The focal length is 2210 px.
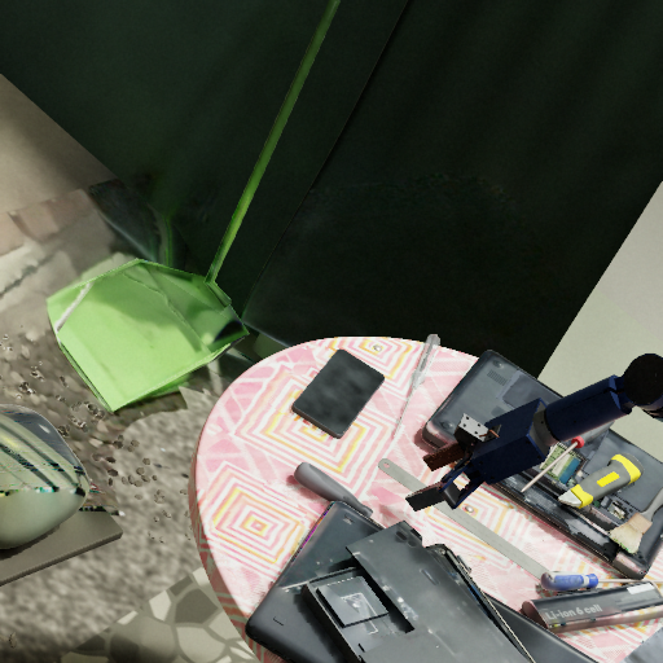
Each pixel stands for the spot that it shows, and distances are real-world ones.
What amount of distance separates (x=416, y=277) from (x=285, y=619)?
1.253m

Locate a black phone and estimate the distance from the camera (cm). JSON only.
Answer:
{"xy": [338, 411], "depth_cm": 278.6}

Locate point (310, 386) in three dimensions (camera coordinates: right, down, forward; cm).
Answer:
(-2.7, 7.0, 280.0)

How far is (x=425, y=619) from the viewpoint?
249.3cm

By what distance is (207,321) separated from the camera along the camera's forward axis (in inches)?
149.66

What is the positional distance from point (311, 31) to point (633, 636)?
1.387 metres

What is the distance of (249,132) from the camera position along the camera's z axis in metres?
3.850

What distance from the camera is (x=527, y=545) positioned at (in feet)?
9.038

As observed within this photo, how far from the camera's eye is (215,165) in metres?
3.918

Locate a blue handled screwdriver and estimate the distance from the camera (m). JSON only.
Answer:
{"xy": [545, 580], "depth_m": 2.689}

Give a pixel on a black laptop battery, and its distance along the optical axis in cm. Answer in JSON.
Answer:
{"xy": [622, 611], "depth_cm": 269.8}

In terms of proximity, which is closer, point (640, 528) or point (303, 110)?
point (640, 528)

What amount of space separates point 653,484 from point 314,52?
105.1 cm

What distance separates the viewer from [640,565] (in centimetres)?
276.3

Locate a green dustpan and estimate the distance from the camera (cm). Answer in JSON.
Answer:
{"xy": [161, 329], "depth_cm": 380.9}

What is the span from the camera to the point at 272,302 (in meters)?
3.724

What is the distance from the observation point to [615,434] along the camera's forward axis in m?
2.946

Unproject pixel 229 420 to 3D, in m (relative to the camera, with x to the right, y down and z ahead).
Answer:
(-0.125, 0.109, 2.705)

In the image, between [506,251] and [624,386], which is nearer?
[624,386]

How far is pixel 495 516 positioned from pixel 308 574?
34.6 centimetres
